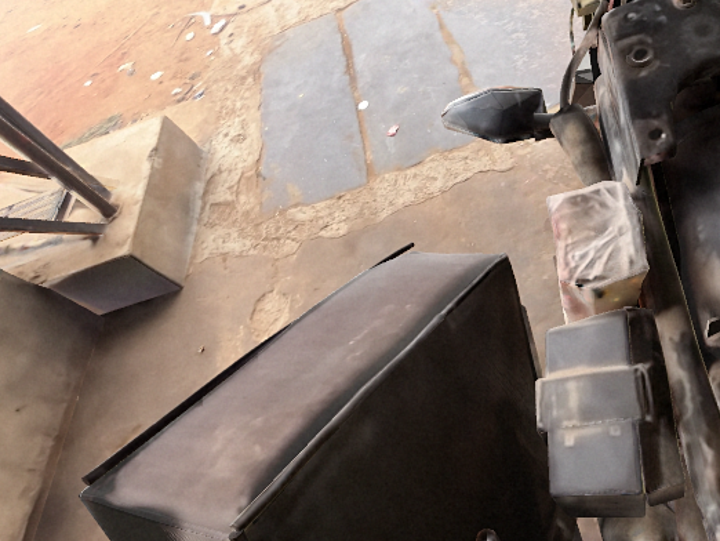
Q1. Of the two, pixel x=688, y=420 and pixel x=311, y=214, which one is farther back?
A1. Measured from the camera, the farther of pixel x=688, y=420 and pixel x=311, y=214 is pixel x=311, y=214.

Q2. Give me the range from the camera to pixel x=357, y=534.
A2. Looking through the camera, pixel x=357, y=534 is about 25.3 centimeters away.

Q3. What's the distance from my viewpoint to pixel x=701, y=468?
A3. Judging by eye, pixel x=701, y=468 is 21.0 centimeters from the camera.

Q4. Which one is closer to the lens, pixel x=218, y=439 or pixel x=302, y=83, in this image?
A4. Pixel x=218, y=439 and pixel x=302, y=83 differ in depth, and the closer of them is pixel x=218, y=439.

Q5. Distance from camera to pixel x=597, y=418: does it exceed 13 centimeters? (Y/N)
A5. Y

